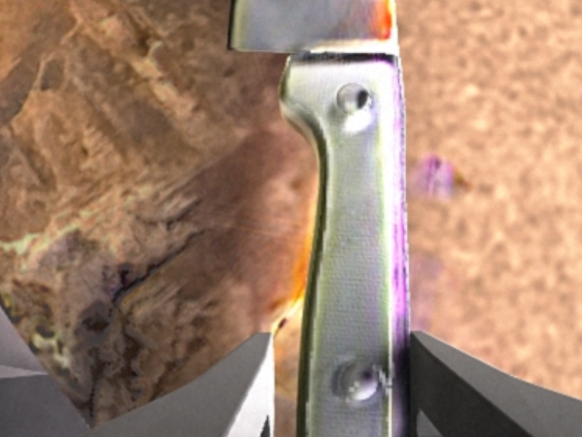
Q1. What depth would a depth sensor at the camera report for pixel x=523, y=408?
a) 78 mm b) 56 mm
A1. b) 56 mm

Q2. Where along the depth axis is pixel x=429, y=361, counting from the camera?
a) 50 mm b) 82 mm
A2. b) 82 mm

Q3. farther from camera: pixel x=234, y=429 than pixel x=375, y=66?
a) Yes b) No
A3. b) No

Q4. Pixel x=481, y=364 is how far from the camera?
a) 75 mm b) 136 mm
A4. a) 75 mm

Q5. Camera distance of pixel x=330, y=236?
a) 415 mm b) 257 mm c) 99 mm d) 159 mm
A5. c) 99 mm

